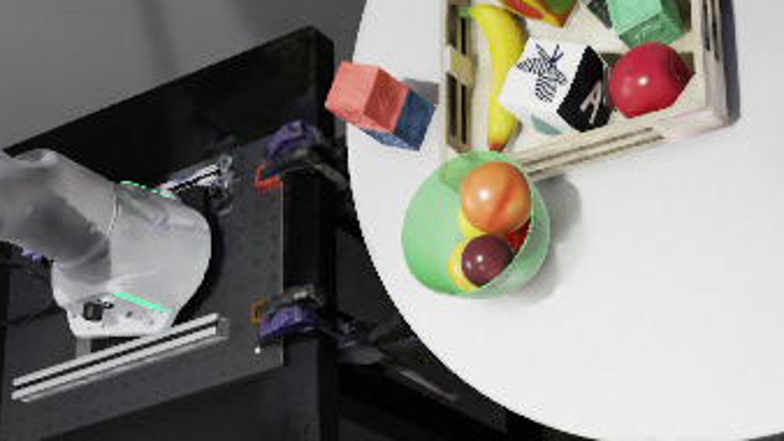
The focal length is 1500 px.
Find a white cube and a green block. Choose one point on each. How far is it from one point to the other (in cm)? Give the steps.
White cube: at (574, 70), depth ≈ 145.4 cm
Green block: at (627, 3), depth ≈ 148.1 cm
Gap in the image plane ≈ 8.8 cm
Depth gap = 148.1 − 145.4 = 2.7 cm
Straight-line distance = √(gap in the image plane² + depth gap²) = √(8.8² + 2.7²) = 9.2 cm
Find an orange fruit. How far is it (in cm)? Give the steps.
Position in the image: (483, 189)
Edge pixels: (484, 165), (507, 234)
Apparent span = √((507 − 484)² + (234 − 165)²) = 73 px
Physical span ≈ 6.9 cm
Distance = focal length × physical span / apparent span = 1500 × 6.9 / 73 = 141.8 cm
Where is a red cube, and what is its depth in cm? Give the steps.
Position in the image: (351, 94)
Edge pixels: (332, 83), (400, 109)
Apparent span = √((400 − 332)² + (109 − 83)²) = 73 px
Physical span ≈ 7.6 cm
Distance = focal length × physical span / apparent span = 1500 × 7.6 / 73 = 156.2 cm
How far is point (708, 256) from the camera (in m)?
1.413
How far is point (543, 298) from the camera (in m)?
1.491
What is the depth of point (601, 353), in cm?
143.9
